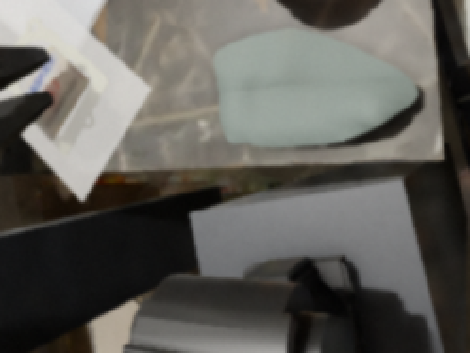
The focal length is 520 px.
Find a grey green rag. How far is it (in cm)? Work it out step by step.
Location: (280, 95)
Edges: (219, 92), (411, 80)
Size in pixels = √((411 − 219)² + (92 − 80)²) = 192 px
Real size ≈ 11.3 cm
Depth = focal length × real size / size in pixels = 520 × 11.3 / 192 = 30.6 cm
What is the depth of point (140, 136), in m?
0.376
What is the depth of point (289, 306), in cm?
19.8
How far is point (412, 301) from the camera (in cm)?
28.9
